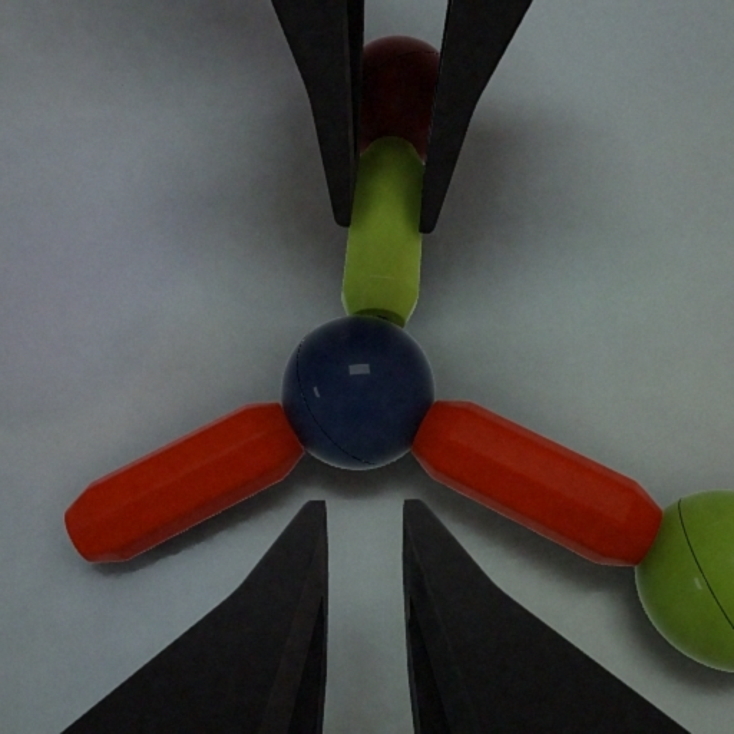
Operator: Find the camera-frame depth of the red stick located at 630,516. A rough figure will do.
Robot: 0.14 m
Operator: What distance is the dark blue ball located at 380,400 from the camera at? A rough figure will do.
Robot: 0.14 m
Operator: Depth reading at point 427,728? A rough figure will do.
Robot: 0.09 m
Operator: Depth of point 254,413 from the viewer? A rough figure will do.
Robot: 0.15 m
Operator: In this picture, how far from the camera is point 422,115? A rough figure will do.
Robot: 0.18 m
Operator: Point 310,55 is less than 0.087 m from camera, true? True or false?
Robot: False
